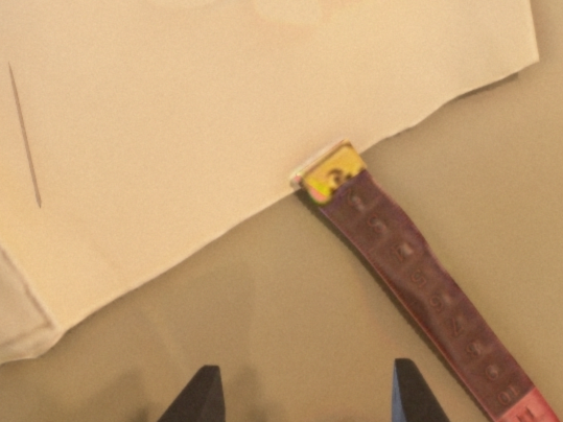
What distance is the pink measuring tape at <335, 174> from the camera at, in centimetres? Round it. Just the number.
22
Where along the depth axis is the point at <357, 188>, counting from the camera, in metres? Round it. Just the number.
0.22
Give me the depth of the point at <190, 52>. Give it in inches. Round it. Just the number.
8
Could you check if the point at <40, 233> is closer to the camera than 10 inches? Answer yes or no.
Yes.
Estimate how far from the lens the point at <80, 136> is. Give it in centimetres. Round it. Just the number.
21
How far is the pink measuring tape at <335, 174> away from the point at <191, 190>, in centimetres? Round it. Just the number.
4
